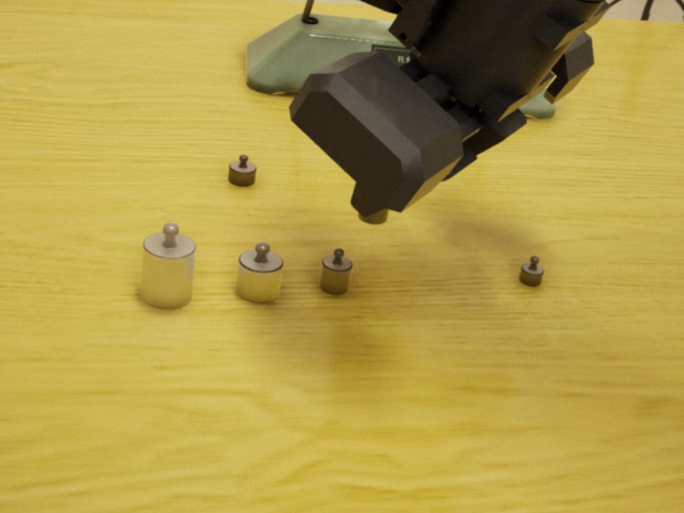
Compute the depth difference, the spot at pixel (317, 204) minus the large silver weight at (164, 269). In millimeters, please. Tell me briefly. I'd say 115 millimetres.
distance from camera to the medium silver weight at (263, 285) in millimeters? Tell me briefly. I'd estimate 583 millimetres.
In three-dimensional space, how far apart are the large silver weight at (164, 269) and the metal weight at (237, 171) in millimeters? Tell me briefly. The distance is about 130 millimetres.
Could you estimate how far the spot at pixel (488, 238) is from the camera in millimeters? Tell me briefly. Roughly 671 millimetres.
